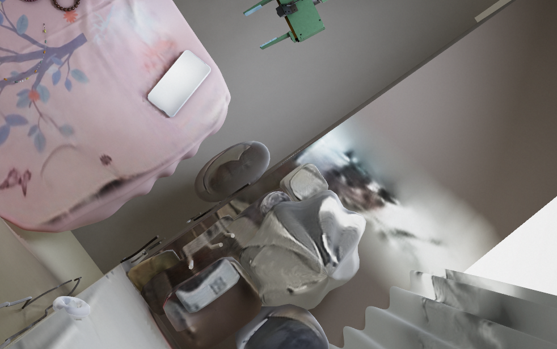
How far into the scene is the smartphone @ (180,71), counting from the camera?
4.1 feet.

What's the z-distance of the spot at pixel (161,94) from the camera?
4.0 feet.

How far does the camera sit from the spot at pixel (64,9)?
4.0 feet.

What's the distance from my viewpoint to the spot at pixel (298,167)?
3.9 feet.

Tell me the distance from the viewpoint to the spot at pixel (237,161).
3.9 feet.

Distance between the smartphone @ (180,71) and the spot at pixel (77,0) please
1.0 feet.

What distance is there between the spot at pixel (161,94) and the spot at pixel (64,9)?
1.0 feet.

